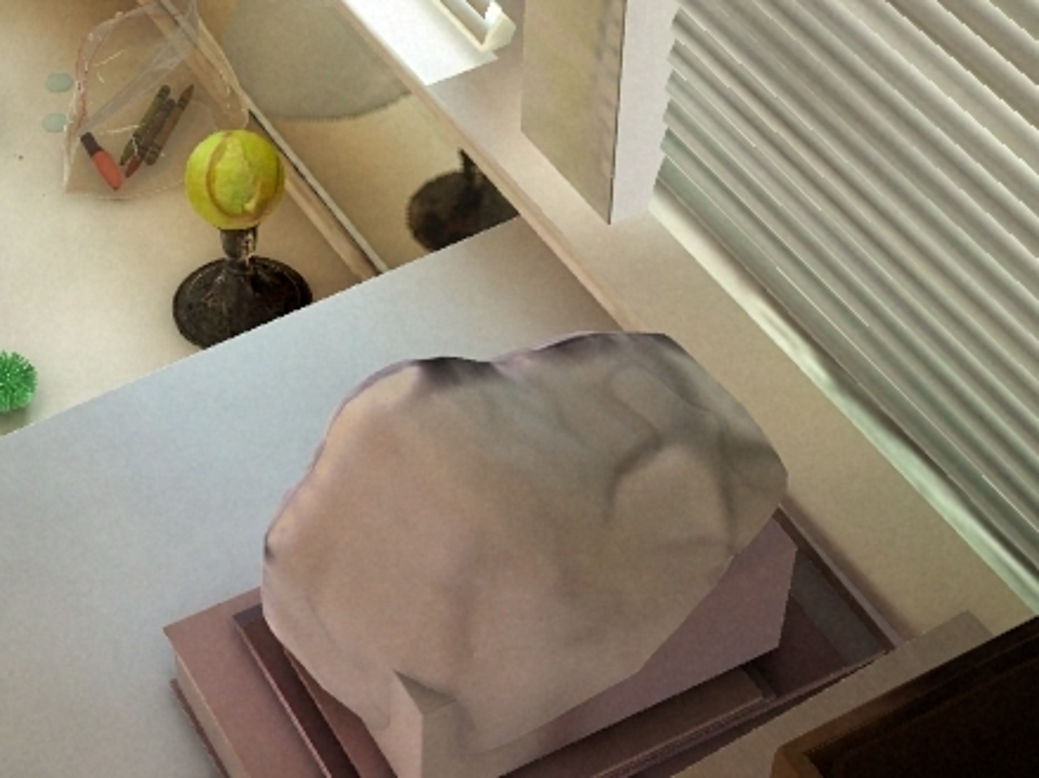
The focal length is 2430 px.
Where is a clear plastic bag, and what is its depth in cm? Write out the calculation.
Position in the image: (147, 117)
Edge pixels: (63, 130), (231, 66)
Apparent size = √((231 − 63)² + (130 − 66)²) = 180 px
Real size ≈ 12.6 cm
Depth = focal length × real size / apparent size = 2430 × 12.6 / 180 = 170.1 cm
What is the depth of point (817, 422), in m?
1.167
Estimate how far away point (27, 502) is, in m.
1.228
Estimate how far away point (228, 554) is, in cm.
120.2
